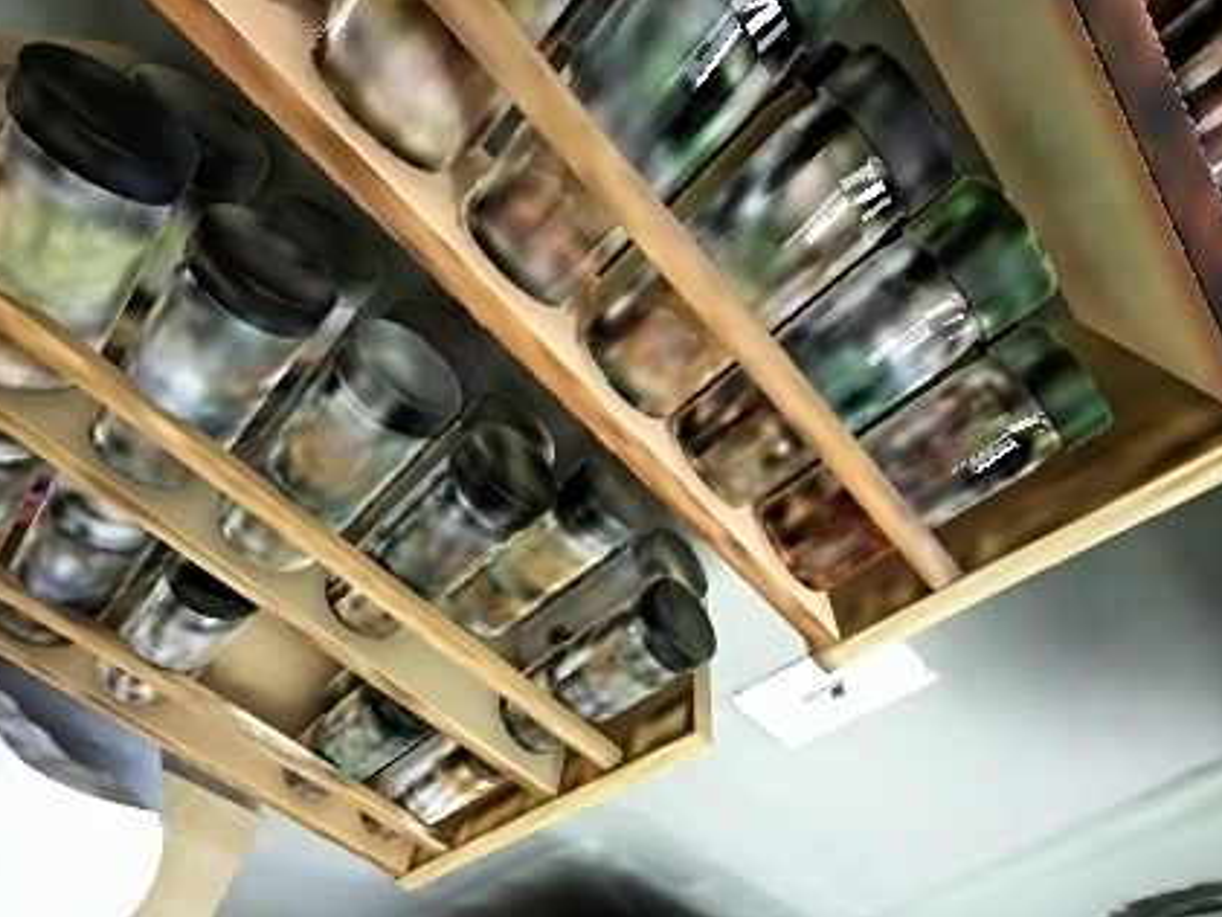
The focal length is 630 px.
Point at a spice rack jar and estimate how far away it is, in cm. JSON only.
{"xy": [105, 140], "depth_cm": 16.4}
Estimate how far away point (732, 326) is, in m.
0.167
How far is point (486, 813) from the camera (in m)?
0.331
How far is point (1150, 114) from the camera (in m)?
0.134
